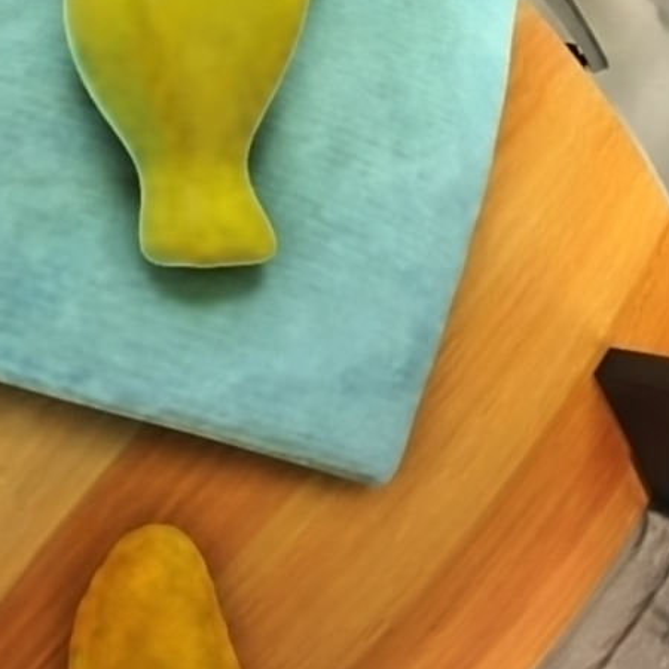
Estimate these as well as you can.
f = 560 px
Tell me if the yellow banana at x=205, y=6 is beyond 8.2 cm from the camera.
no
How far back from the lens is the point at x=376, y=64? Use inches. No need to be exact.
roughly 3 in
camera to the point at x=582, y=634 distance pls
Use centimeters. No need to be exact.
roughly 11 cm
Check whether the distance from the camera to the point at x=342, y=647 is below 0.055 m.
no
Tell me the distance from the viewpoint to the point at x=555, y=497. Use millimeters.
roughly 112 mm
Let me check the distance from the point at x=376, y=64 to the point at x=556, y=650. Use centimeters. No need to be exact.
roughly 13 cm
